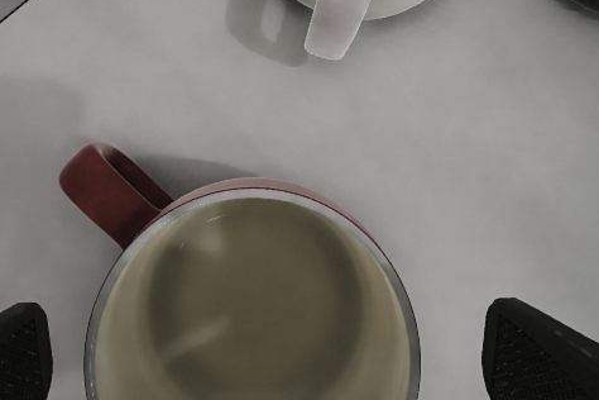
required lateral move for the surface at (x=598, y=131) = Right.
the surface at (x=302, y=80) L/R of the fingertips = Right.
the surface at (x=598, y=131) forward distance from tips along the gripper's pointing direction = 10.8 cm.
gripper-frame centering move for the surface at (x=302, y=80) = 1.6 cm right, 4.6 cm up.
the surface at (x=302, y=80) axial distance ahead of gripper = 11.6 cm.
